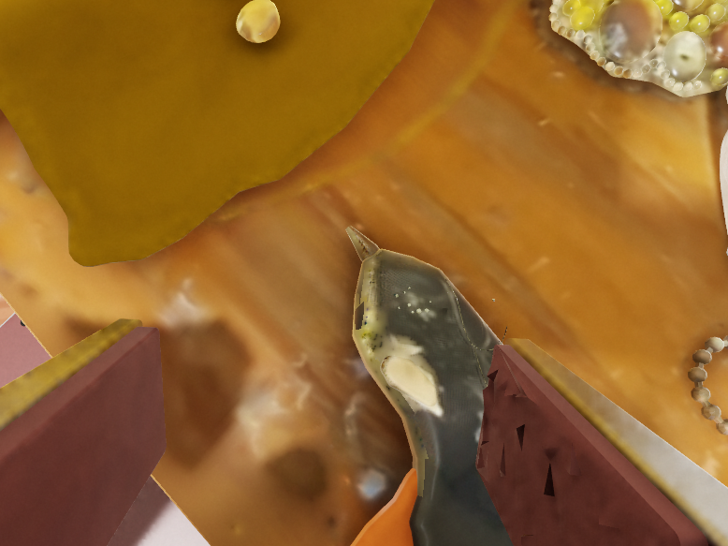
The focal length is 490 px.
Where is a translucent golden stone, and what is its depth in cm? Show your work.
Position in the image: (259, 16)
Edge pixels: (236, 21), (279, 21)
Span in pixels = 279 - 236 = 43 px
Actual span ≈ 1.6 cm
Distance = focal length * actual span / span in pixels = 490 * 1.6 / 43 = 18.2 cm
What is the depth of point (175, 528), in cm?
64.2
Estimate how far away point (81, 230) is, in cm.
16.5
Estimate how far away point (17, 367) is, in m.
0.678
